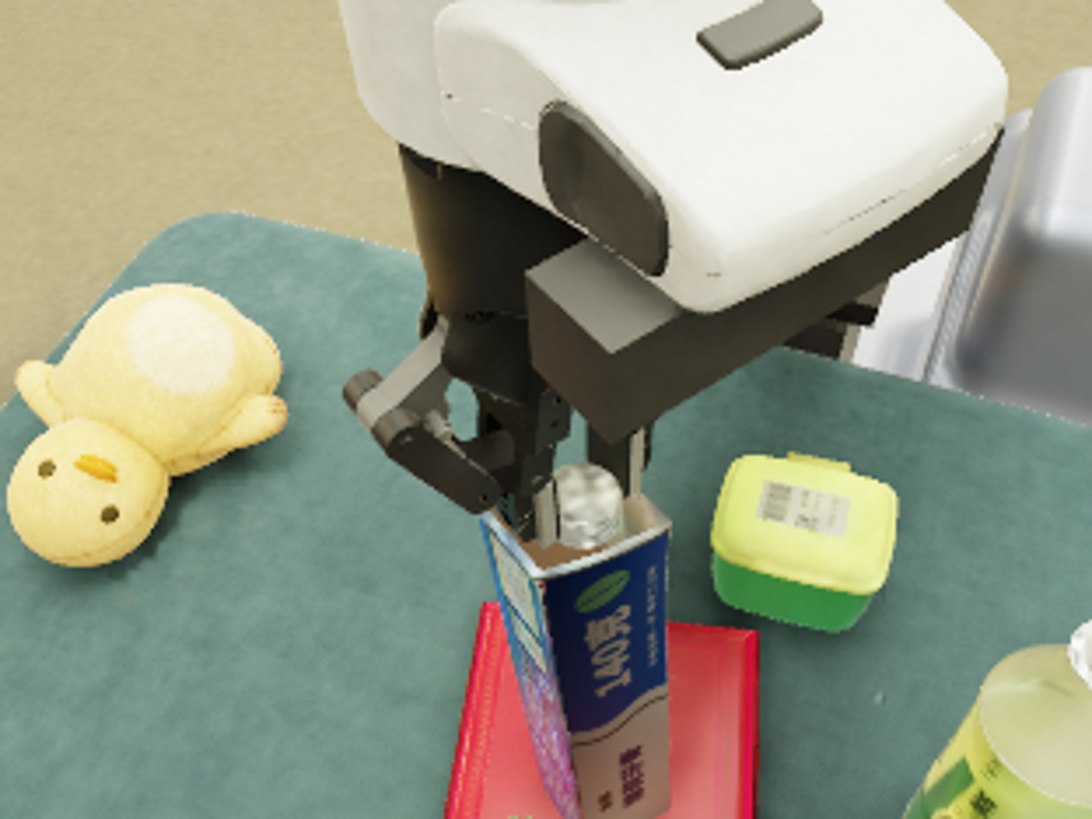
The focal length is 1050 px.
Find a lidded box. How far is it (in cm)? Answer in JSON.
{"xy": [813, 558], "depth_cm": 54.3}
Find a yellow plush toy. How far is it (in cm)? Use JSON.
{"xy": [96, 463], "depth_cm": 62.6}
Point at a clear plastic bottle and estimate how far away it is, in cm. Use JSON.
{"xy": [1006, 803], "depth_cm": 40.1}
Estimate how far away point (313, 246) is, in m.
0.852
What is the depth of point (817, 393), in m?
0.690
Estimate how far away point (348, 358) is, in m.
0.770
